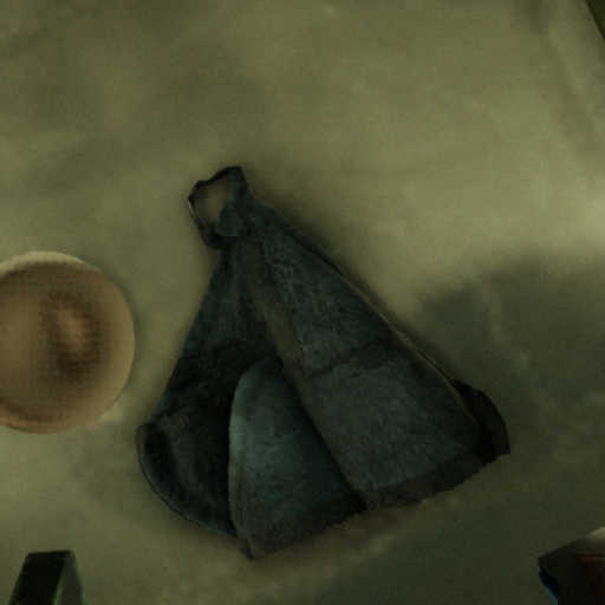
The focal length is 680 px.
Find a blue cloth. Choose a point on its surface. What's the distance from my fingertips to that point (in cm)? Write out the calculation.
Where the fingertips would meet: pixel (319, 533), depth ~ 13.4 cm
Blue cloth: pixel (253, 421), depth ~ 37.8 cm
Forward = object depth - fingertip depth = 37.8 - 13.4 = 24.4 cm
Right of the fingertips ~ -3.1 cm
Down from the fingertips ~ 2.1 cm
Distance = sqrt(forward**2 + right**2 + down**2) = sqrt(24.4**2 + (-3.1)**2 + 2.1**2) = 24.7 cm
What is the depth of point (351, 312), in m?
0.356
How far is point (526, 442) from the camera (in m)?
0.400
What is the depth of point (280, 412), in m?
0.375
